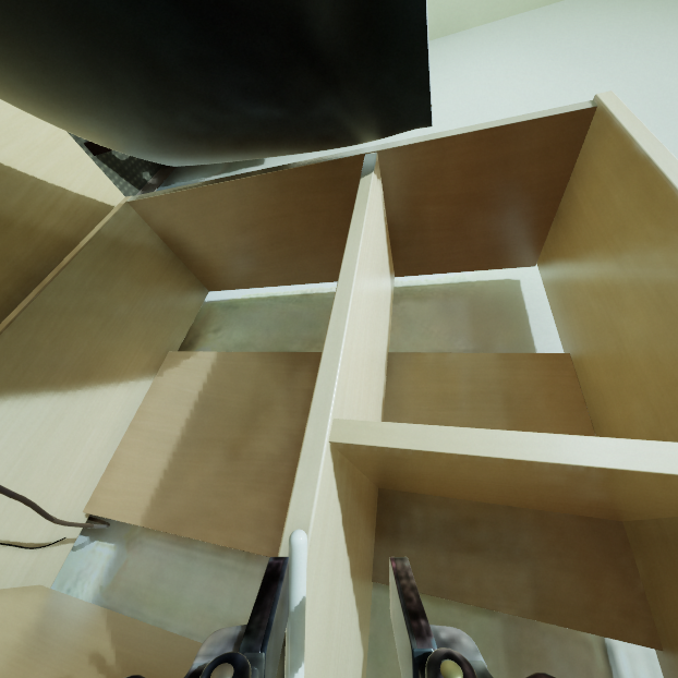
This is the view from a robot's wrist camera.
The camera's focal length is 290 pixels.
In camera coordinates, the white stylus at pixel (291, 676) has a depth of 12.8 cm.
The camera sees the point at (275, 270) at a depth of 64.1 cm.
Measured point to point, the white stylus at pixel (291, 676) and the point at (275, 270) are 60.7 cm apart.
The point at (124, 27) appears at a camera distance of 18.9 cm.
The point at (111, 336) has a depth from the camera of 51.2 cm.
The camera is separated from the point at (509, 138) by 37.0 cm.
